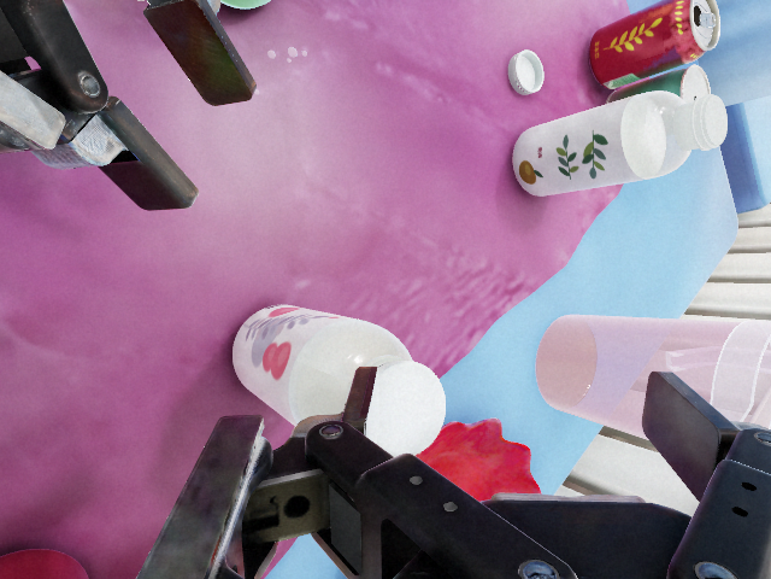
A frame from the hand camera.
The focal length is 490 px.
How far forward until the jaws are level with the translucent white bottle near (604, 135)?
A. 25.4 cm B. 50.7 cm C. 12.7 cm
A. 25.4 cm
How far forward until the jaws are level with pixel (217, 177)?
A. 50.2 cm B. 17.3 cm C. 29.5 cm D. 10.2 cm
B. 17.3 cm
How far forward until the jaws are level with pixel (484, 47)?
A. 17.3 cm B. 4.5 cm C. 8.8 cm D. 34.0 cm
D. 34.0 cm
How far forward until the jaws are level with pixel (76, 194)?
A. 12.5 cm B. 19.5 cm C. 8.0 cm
A. 12.5 cm
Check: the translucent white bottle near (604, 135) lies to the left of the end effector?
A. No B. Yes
A. No
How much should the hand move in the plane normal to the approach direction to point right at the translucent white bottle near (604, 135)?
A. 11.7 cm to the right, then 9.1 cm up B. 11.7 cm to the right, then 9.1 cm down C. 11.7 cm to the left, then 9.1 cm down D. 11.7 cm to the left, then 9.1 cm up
A. 11.7 cm to the right, then 9.1 cm up
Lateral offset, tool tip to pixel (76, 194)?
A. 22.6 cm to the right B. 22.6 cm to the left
B. 22.6 cm to the left
